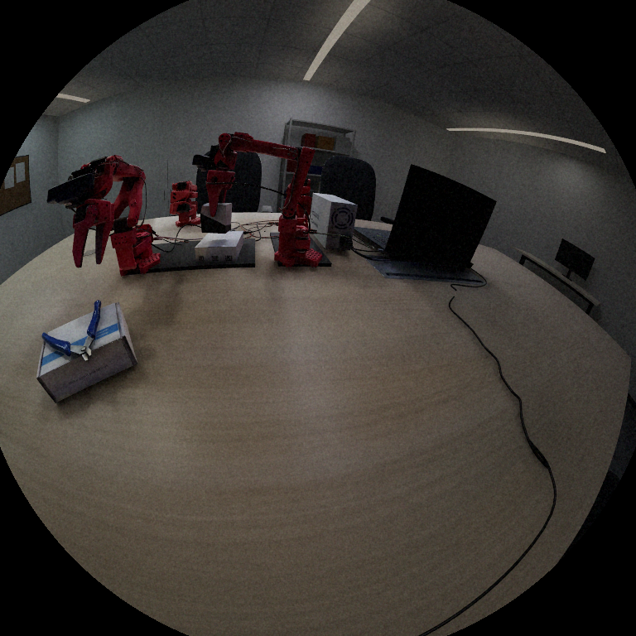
Estimate depth: the blue handled pliers at (96, 317). (in cm) Round it.
Looks like 20 centimeters.
Say which is more distant from the camera: the small box at (221, 221) or pixel (129, 451).
I think the small box at (221, 221).
how much further back is pixel (236, 314) compared to pixel (450, 392)
(in cm) Round it.
That's about 8 centimeters.
pixel (418, 288) further from lens than the blue striped box at (58, 381)
(yes/no)
Yes
Give the depth of the white box at (223, 242) relative to the camera. (in cm) Round it.
48 centimeters or so.
